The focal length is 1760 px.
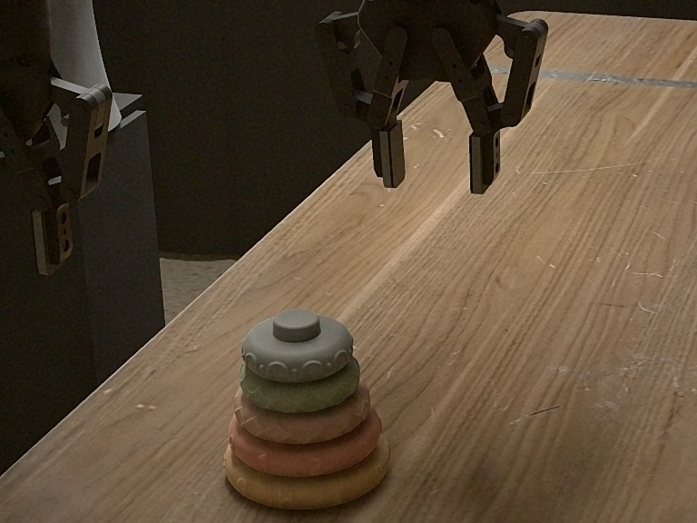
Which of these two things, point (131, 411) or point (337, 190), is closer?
point (131, 411)

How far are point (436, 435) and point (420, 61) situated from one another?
0.722 ft

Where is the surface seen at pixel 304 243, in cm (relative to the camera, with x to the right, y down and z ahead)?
(-3.3, -1.3, 132.4)

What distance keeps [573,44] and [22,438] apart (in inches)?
26.34

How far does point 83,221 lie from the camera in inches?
61.10

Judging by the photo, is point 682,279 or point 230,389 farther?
point 682,279

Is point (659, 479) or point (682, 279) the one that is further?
point (682, 279)

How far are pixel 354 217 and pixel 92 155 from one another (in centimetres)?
47.8

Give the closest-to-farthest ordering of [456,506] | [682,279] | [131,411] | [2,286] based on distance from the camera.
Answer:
[456,506] < [131,411] < [682,279] < [2,286]

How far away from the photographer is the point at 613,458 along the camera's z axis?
100.9 centimetres

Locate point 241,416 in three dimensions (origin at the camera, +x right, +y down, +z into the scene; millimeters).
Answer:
(-59, 85, 972)

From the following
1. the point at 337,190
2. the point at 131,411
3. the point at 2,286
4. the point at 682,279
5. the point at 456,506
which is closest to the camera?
the point at 456,506

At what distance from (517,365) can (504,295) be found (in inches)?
4.27

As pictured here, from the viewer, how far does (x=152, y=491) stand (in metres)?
0.996

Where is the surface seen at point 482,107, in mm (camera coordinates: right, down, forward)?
(77, -89, 1018)

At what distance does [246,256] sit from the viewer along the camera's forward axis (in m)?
1.306

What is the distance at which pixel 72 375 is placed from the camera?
161.4 cm

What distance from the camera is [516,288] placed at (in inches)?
48.52

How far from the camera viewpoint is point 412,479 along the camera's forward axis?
0.996 m

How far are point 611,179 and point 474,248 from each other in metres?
0.178

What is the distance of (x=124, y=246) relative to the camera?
1.630m

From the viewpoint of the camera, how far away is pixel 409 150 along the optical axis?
150.6 centimetres

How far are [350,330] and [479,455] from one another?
0.621ft
